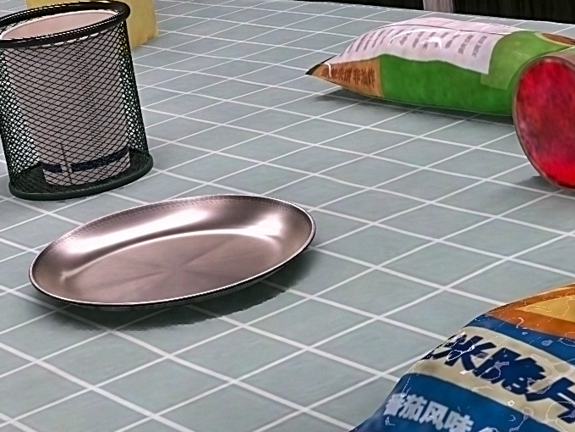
The distance from the camera to point <457, 193> comes out to 880 millimetres.
The distance from the black mesh cup at <30, 177> to the silver metal saucer at <123, 254> is 181 millimetres.
The 3D distance between point <457, 193> and point <315, 319> comes to 165 millimetres.
In this image, the depth of the black mesh cup at <30, 177> is roughly 1022 millimetres.
In camera coordinates, the silver metal saucer at <123, 254> has a depth of 861 millimetres.
The camera sees point <151, 271> at a depth of 830 millimetres.
From the lens, point <148, 245> is about 869 millimetres away.
